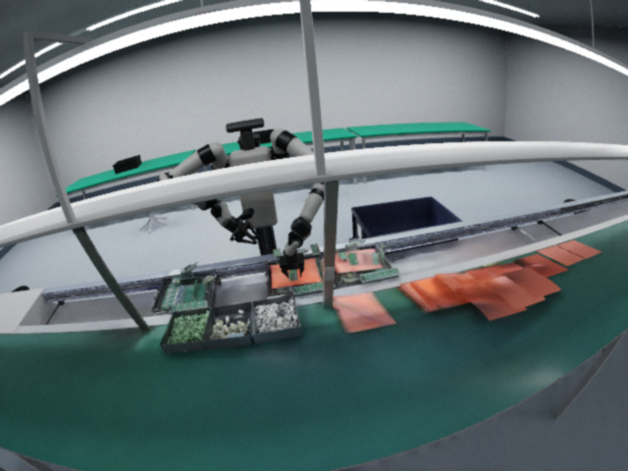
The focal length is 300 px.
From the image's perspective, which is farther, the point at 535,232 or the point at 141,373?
the point at 535,232

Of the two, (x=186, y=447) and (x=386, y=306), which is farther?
(x=386, y=306)

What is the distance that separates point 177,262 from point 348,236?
5.679 ft

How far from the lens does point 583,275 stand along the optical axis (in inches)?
38.40

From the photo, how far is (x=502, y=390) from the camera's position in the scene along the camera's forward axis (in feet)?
2.137

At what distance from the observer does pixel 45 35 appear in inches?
19.04

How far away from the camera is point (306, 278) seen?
1299 millimetres

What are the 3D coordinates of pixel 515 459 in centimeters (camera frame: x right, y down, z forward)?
(97.6, 108.5, 95.5)

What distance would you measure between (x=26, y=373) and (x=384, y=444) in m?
1.324

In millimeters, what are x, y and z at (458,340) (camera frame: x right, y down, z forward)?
(453, 330, 839)

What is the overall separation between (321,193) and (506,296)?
0.813 meters

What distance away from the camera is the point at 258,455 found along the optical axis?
1.932 feet

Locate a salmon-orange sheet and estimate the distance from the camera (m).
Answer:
(360, 308), 1.073 m

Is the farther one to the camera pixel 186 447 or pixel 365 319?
pixel 365 319

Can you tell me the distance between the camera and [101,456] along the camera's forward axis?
1.740 ft

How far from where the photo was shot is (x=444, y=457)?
3.533 feet

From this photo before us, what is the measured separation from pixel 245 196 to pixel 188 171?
317 millimetres

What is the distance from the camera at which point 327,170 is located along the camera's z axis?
0.796m
